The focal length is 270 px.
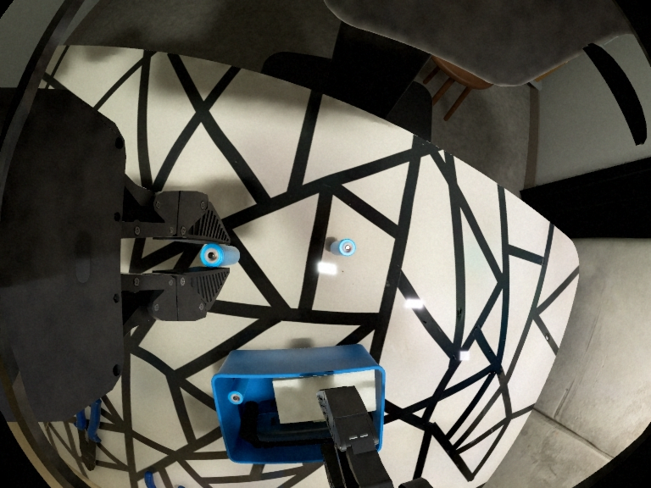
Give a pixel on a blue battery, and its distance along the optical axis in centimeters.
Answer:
(214,255), 19.1 centimeters

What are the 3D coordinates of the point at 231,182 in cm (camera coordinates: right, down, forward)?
(-12.3, -8.1, 33.7)

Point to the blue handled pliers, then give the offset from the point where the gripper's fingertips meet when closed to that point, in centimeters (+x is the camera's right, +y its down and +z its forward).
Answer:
(93, 429), offset (-32.0, 31.7, 7.4)

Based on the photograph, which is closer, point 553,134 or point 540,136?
point 553,134

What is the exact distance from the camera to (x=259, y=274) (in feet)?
1.110

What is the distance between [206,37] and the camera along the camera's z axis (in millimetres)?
1014

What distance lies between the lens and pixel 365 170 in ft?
1.178

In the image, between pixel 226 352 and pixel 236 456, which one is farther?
pixel 226 352

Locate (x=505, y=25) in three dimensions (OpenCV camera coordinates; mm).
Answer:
(101, -122, 93)

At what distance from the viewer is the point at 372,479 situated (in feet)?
0.360

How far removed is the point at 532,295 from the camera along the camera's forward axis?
0.391m

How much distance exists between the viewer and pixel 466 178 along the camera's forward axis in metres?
0.379

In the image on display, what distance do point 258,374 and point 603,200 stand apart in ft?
4.009

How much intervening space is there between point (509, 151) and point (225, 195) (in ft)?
4.860

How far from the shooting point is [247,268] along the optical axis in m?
0.337

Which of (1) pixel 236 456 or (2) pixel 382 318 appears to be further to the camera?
(2) pixel 382 318

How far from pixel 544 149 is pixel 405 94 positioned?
969mm

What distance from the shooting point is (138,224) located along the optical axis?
9.2cm

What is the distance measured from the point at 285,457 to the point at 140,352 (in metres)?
0.249
